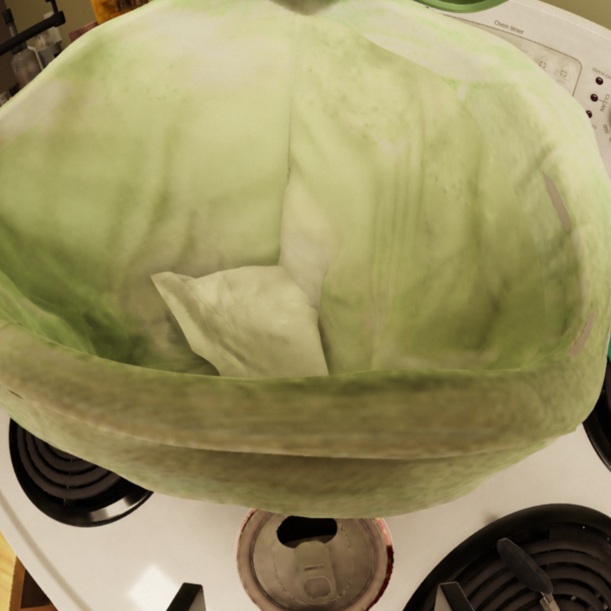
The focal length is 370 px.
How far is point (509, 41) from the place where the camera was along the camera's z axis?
238mm

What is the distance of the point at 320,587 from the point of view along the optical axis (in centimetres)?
10.7

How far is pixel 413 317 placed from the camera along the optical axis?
0.16 m

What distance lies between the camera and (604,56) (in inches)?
7.62

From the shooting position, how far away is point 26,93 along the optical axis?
0.14 metres

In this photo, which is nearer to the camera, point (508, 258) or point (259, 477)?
point (259, 477)

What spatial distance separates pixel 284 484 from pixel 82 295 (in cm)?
19.5

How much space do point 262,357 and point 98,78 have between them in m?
0.22

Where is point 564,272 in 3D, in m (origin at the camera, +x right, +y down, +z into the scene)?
(0.069, -0.010, 0.082)

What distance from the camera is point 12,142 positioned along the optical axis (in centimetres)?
14.4

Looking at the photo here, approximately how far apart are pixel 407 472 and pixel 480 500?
0.20 m

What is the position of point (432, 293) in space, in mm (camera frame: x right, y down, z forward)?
(53, -5, 150)

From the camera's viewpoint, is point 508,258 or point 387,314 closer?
point 508,258

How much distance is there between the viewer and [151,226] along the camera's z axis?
23.3cm

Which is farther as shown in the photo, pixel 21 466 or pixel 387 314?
pixel 21 466

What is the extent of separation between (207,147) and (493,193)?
0.17 m

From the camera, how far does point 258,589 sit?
0.354 ft
